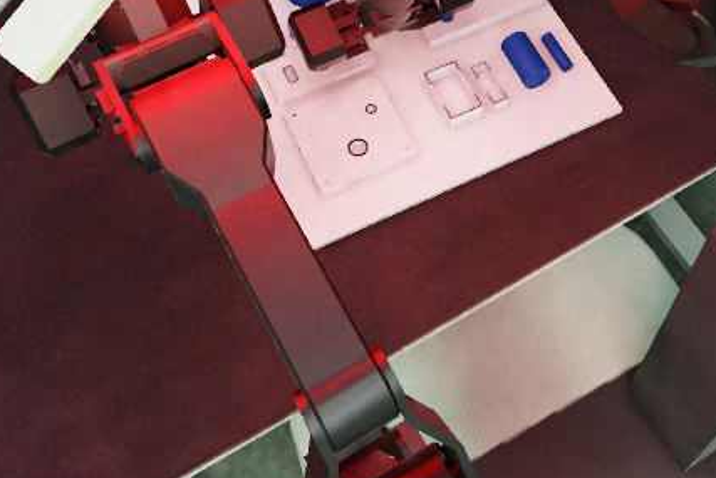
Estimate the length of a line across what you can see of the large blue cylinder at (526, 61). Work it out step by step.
True size ~ 6.6 cm
Edge pixels: (509, 35), (541, 84)
Size in pixels = sqrt((541 - 509)**2 + (84 - 35)**2) = 59 px
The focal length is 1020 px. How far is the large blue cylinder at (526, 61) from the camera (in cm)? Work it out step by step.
Distance = focal length * true size / size in pixels = 1020 * 6.6 / 59 = 114.1 cm
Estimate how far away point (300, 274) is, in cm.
52.9
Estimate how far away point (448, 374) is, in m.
1.543
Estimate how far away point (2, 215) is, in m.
1.031
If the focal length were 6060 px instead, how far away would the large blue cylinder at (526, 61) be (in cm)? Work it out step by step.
Distance = focal length * true size / size in pixels = 6060 * 6.6 / 59 = 677.9 cm
